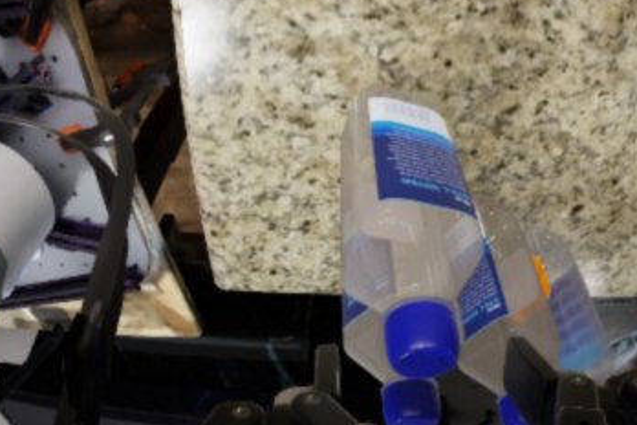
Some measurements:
gripper to the clear bottle at (x=399, y=215) move?? left right up down fwd back Answer: 0.5 cm to the left, 5.2 cm up and 2.8 cm forward
Is the spot at (x=315, y=43) to the gripper's left or to its right? Answer: left
For the fingertips to meet the spot at (x=10, y=61), what sideways, vertical and forward/back shift is required? Answer: 34.4 cm to the left, 19.0 cm up and 19.3 cm forward
Does the TCP fall short of the spot at (x=315, y=43) after 9.3 cm along its heading? Answer: yes
